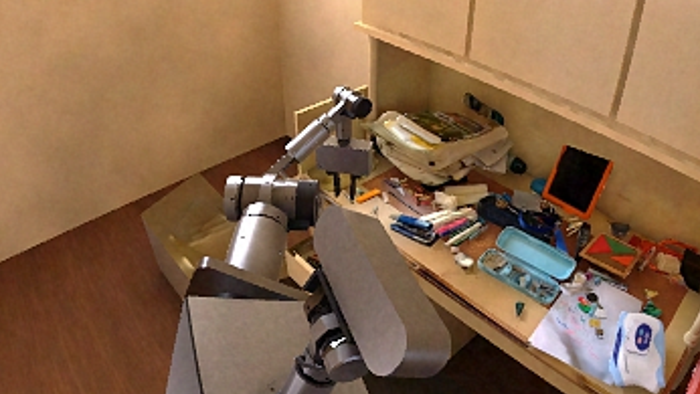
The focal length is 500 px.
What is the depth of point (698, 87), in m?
0.802
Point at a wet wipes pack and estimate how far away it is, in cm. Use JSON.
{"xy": [634, 334], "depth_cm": 96.4}
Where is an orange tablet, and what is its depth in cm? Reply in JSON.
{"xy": [581, 168], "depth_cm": 141.6}
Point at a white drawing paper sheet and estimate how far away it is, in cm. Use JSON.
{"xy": [555, 332], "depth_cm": 106.0}
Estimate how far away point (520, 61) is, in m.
1.093
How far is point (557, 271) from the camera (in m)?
1.204
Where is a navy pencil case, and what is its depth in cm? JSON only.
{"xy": [488, 207], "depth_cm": 137.5}
